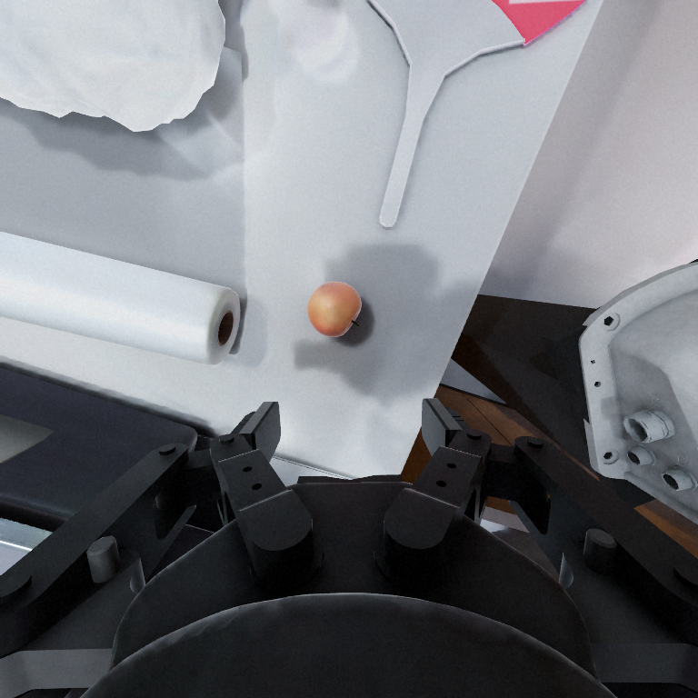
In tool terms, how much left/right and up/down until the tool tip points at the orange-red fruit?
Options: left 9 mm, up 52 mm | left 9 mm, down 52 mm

left 9 mm, up 52 mm

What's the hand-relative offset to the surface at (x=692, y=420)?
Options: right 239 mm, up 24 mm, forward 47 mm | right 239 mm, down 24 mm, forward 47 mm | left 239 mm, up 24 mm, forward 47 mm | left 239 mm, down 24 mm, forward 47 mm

right 239 mm, down 24 mm, forward 47 mm

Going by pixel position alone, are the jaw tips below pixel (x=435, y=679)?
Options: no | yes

no

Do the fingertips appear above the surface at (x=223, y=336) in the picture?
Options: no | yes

no

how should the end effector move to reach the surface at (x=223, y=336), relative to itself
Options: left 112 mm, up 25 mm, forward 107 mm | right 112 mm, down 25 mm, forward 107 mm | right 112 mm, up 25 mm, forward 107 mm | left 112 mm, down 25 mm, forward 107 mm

left 112 mm, up 25 mm, forward 107 mm

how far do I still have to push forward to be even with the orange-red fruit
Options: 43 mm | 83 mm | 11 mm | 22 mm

83 mm

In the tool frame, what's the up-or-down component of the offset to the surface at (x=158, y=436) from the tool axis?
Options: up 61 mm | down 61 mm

down 61 mm

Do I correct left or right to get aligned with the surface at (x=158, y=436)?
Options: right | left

left

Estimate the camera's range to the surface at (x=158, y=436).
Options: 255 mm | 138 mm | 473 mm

255 mm

